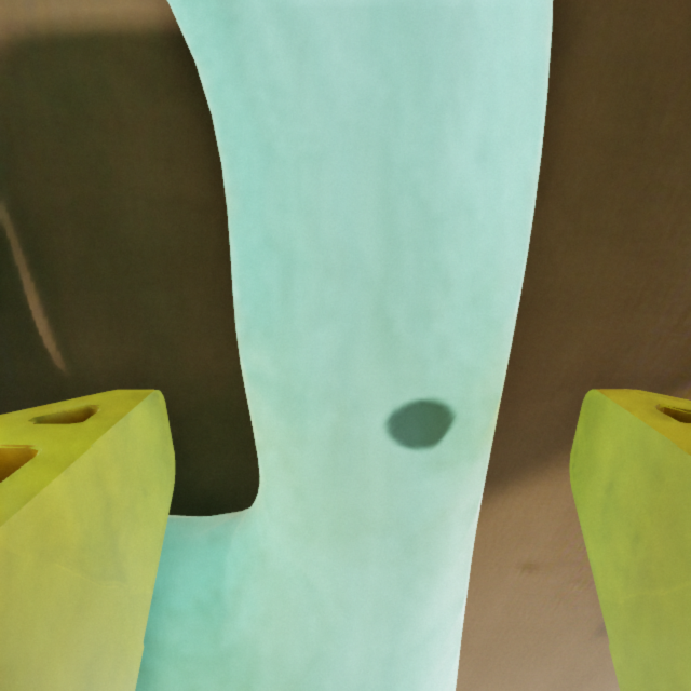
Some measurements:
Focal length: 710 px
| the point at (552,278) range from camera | 11.4 cm |
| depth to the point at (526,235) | 6.4 cm |
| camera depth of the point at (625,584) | 7.5 cm |
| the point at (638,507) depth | 7.2 cm |
